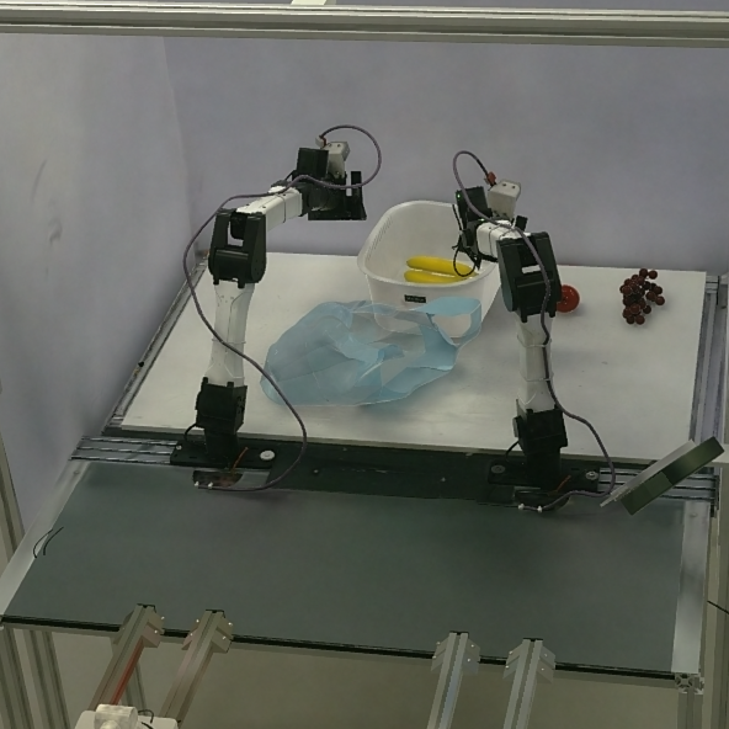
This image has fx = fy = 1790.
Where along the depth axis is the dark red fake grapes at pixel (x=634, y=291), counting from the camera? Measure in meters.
around 3.68 metres
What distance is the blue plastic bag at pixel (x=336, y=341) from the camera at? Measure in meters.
around 3.39 metres
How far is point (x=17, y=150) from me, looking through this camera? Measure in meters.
around 3.15 metres
